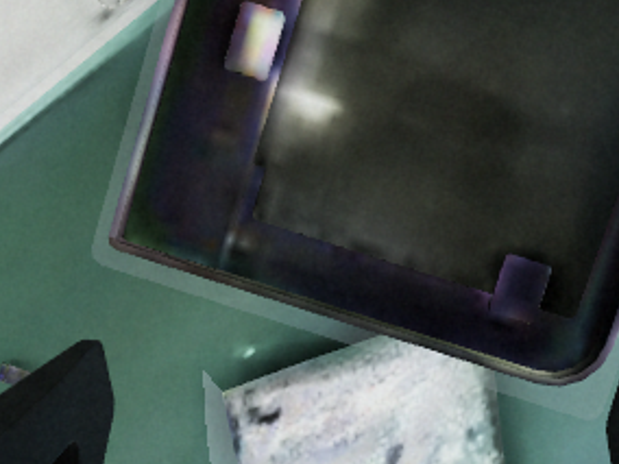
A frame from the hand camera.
How far away from the viewer does the spot at (x=526, y=129) sit?

13.5 cm

Need to know if the spot at (x=192, y=42) is further from the camera than the spot at (x=319, y=393). Answer yes or no.

No

Tell me the distance between the spot at (x=524, y=251) and the spot at (x=192, y=42).

6.9 cm

How far into the scene is the spot at (x=607, y=70), counting from the camera?

13.3 cm

Compute the depth of the spot at (x=197, y=232) in camera coordinates.

14.0 cm

The spot at (x=393, y=114) closer than 6.3 cm to the lens? Answer yes or no.

No

I want to know how far the spot at (x=393, y=114) is from the spot at (x=607, y=70).

3.7 cm

The spot at (x=526, y=129) and the spot at (x=197, y=232): distance?

6.1 cm

